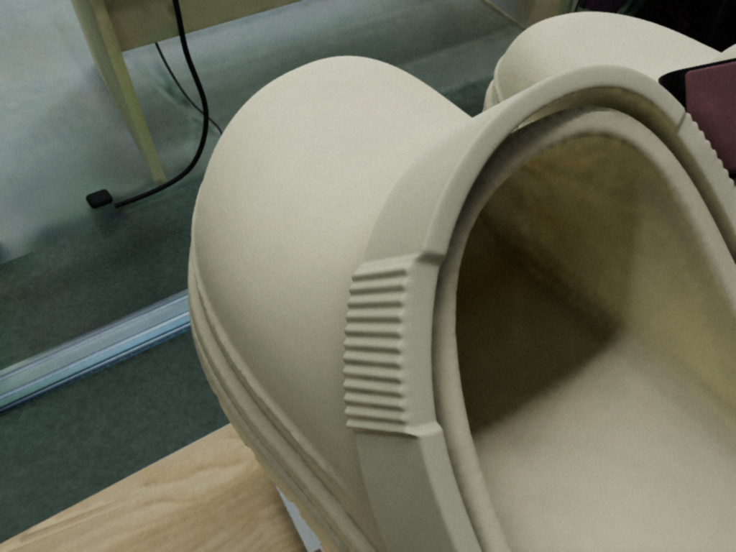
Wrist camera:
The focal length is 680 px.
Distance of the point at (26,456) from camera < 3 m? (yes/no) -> yes
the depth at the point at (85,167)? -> 1.630 m
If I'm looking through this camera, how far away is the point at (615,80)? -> 0.128 m
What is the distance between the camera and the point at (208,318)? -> 0.195 m
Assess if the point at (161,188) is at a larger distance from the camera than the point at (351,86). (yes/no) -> yes
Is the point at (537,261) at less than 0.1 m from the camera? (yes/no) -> no
